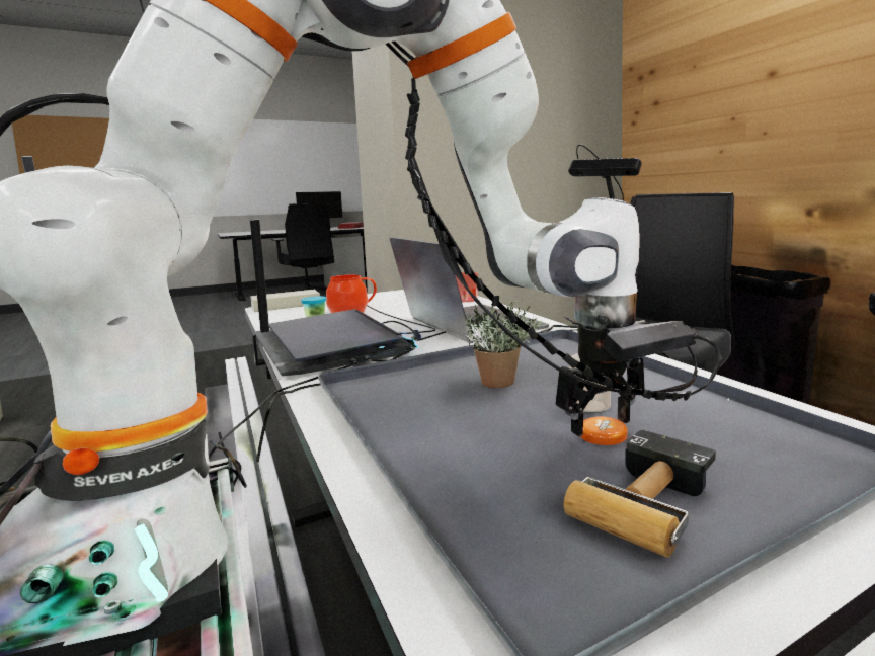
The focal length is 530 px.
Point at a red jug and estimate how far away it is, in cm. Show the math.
Pixel: (353, 296)
Endpoints: (326, 294), (375, 294)
Size in the image = 375 − 326 = 49 px
True size ≈ 16.0 cm
Distance from the camera = focal length × true size ÷ size in the image = 530 × 16.0 ÷ 49 = 173.1 cm
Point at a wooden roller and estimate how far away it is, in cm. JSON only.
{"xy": [607, 509], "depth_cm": 56.5}
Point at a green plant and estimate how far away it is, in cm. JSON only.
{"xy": [492, 369], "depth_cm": 100.6}
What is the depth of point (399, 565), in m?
0.540
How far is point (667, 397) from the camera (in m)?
0.653
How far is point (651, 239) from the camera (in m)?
2.281
